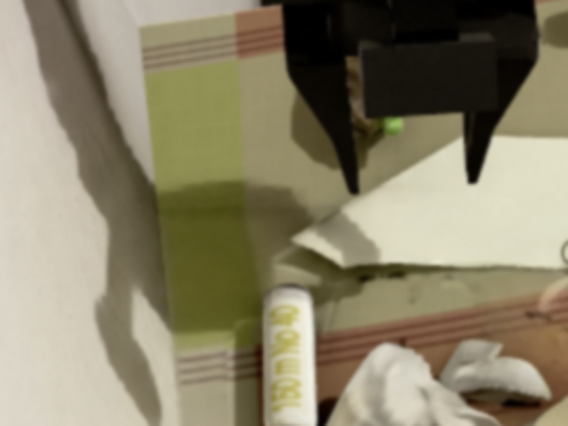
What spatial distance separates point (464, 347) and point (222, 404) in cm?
9.3

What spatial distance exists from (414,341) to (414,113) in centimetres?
17.8

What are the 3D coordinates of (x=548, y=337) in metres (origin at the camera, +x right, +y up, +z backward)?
(0.098, -0.046, -0.966)

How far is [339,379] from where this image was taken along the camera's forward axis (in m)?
0.970

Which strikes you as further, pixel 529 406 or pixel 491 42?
pixel 529 406

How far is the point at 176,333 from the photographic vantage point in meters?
0.999

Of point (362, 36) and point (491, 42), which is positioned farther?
point (362, 36)

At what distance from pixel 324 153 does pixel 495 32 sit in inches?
6.84

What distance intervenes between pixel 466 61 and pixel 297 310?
18.7 centimetres

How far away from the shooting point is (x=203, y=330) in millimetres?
997

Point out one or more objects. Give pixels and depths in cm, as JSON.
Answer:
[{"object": "small white scrap", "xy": [502, 379], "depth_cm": 94.5}]

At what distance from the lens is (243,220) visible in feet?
3.380

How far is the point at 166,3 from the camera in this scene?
1.219 meters

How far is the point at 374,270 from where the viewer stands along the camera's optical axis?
3.285 feet

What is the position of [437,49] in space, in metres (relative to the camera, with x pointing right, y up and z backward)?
(0.048, 0.051, -0.812)

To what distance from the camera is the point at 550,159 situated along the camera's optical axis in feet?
3.332

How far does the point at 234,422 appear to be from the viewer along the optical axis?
966 millimetres
